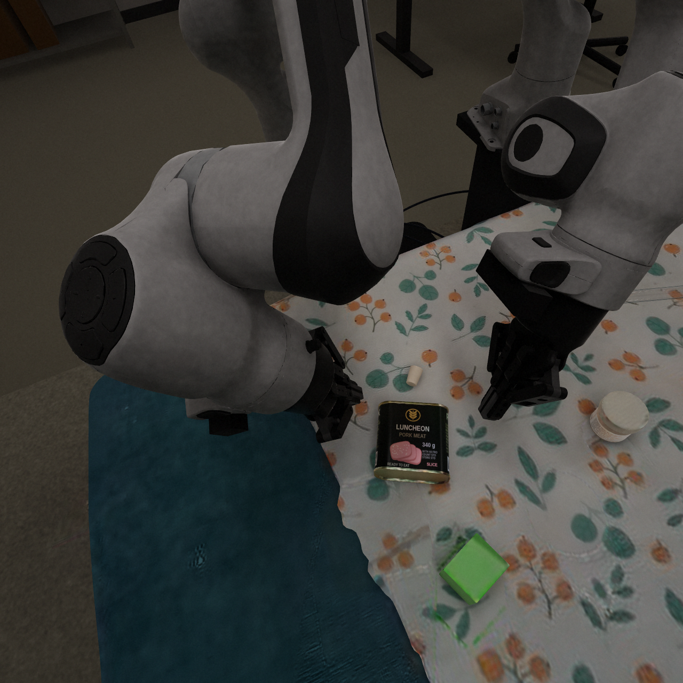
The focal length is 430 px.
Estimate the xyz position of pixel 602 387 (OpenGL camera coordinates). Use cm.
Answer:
(37.6, -6.6, -62.6)

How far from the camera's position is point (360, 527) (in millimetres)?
552

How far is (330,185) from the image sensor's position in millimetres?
223

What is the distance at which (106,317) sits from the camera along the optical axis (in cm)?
22.5

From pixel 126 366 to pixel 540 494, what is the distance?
1.711ft

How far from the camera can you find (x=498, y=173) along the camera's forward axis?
962mm

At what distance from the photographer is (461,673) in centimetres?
46.3

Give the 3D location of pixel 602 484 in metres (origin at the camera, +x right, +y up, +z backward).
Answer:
(0.333, -0.183, -0.555)

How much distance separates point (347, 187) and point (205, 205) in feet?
0.302

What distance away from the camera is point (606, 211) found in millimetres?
357

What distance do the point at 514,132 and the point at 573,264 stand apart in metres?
0.148

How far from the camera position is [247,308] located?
0.964 feet

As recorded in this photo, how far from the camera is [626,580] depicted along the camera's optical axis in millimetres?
496

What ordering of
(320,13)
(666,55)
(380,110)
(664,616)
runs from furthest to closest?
(664,616)
(666,55)
(380,110)
(320,13)

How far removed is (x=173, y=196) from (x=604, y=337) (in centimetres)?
65.7

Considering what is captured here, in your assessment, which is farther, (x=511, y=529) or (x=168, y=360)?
(x=511, y=529)

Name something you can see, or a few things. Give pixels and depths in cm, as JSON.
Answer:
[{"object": "meat can", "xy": [412, 432], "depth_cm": 56.3}, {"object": "green cube", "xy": [481, 562], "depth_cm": 47.7}]

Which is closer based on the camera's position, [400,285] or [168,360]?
[168,360]
